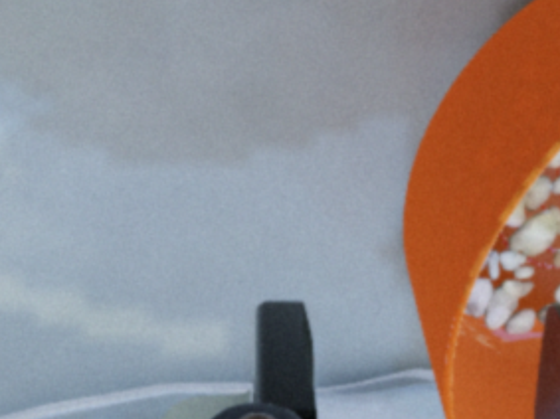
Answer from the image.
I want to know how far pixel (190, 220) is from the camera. 21.1 centimeters
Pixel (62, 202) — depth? 20.1 centimeters
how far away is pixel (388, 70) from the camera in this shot 20.6 centimeters
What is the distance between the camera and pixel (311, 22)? 19.7 centimeters
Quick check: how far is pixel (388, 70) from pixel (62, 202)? 6.5 centimeters
